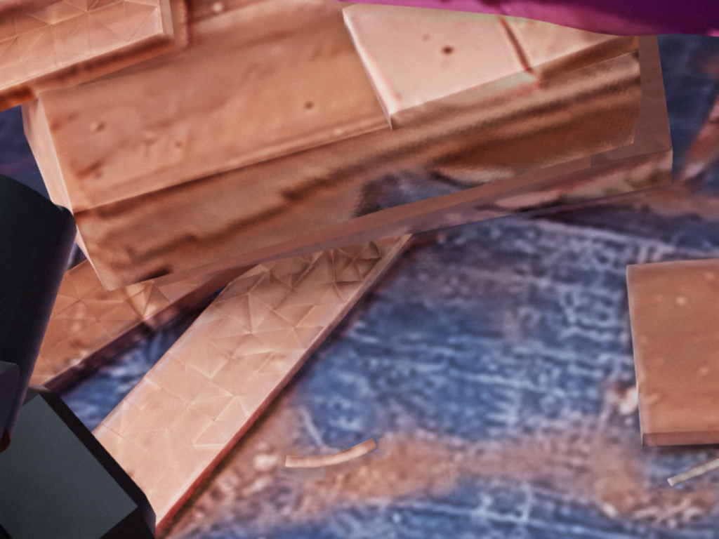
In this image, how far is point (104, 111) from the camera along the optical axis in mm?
869

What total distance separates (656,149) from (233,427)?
0.177m

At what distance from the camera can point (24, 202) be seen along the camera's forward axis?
0.677 m

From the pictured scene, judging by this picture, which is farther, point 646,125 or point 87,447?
point 646,125

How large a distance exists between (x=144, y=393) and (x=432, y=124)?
0.150 metres

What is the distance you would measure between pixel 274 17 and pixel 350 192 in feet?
0.208

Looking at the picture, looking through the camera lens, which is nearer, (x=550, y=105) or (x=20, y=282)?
(x=20, y=282)

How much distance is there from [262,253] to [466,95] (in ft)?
0.373

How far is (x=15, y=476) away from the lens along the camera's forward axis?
764mm

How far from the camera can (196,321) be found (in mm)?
946

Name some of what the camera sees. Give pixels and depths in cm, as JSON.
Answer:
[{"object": "wood shaving", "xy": [290, 461], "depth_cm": 91.4}]

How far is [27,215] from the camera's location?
67.7cm

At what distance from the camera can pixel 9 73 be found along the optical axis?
2.873ft

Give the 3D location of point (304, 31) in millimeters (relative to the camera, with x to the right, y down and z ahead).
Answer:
(-18, -78, 882)

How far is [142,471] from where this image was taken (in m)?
0.911

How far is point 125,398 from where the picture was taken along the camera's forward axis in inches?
36.59

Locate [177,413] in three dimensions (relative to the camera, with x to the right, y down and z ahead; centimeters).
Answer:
(-6.2, 4.9, 92.4)

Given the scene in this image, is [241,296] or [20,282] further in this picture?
[241,296]
